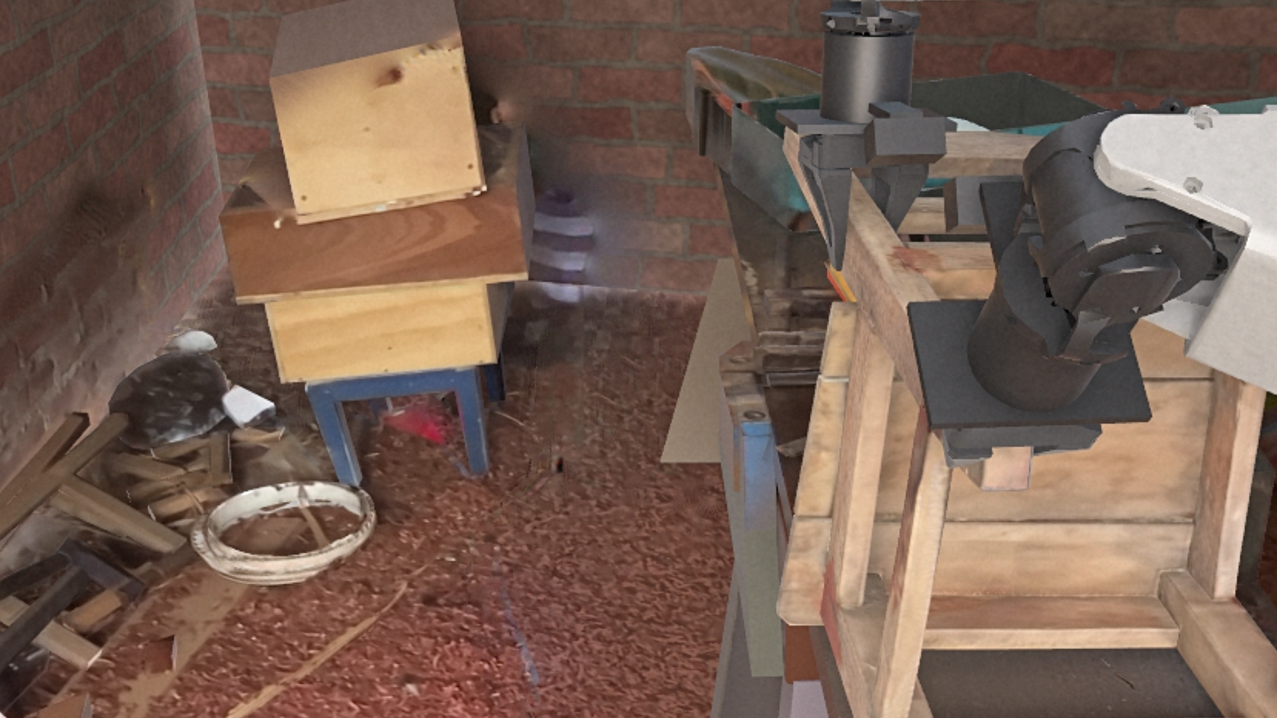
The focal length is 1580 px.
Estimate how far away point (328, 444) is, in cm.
288.8
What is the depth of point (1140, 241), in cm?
59.7
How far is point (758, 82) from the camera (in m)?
2.062
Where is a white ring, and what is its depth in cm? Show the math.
Pixel: (281, 567)
Edge pixels: (209, 544), (375, 520)
Span in pixels = sqrt((375 - 209)**2 + (544 - 520)**2) = 168 px
Actual span ~ 28.5 cm
Distance = focal length * actual span / span in pixels = 1580 * 28.5 / 168 = 268.0 cm
